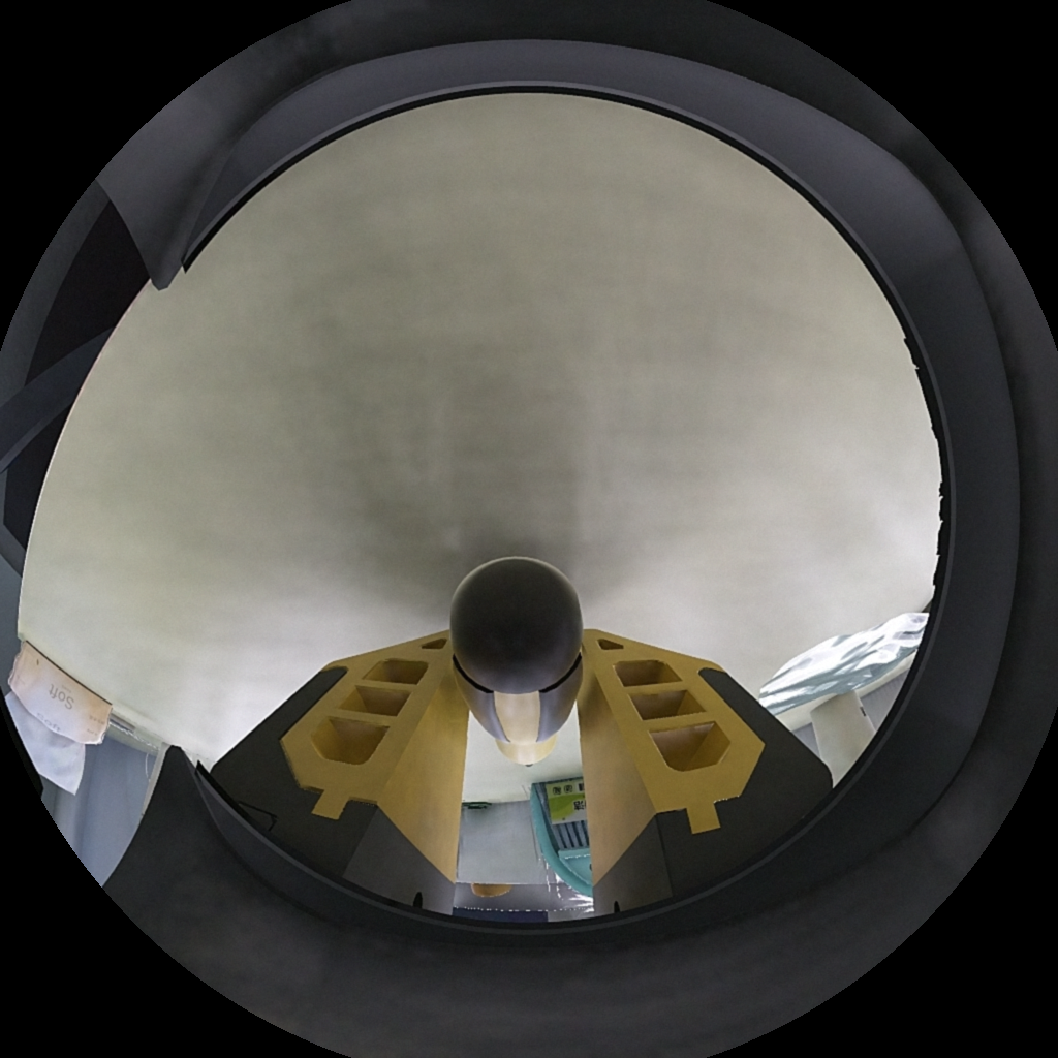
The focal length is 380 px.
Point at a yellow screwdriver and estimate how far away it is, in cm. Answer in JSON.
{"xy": [506, 686], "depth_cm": 5.8}
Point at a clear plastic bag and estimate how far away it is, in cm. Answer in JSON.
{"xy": [862, 665], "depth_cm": 18.4}
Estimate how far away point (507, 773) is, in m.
0.273
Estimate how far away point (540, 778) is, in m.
0.307
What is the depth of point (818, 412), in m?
0.061
